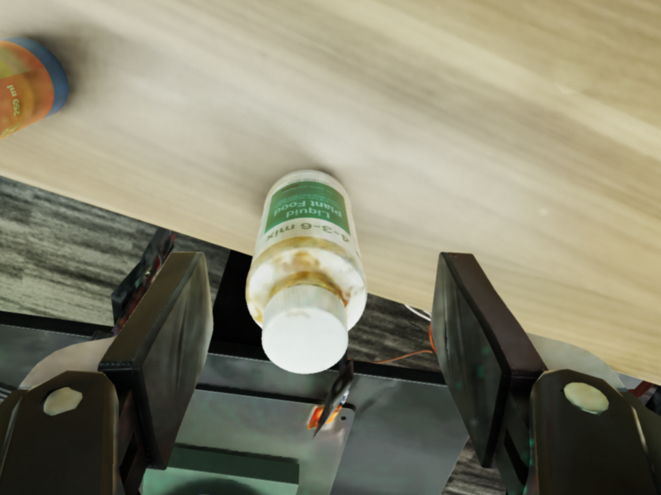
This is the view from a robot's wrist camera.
distance camera the point at 419,49
Roughly is fine.
Around 19cm.
How far is the point at 201,153 from me, looking through this camera? Roughly is fine.
Around 21cm.
Next: the point at 520,59 or the point at 438,242, which is closer to the camera?
The point at 520,59.
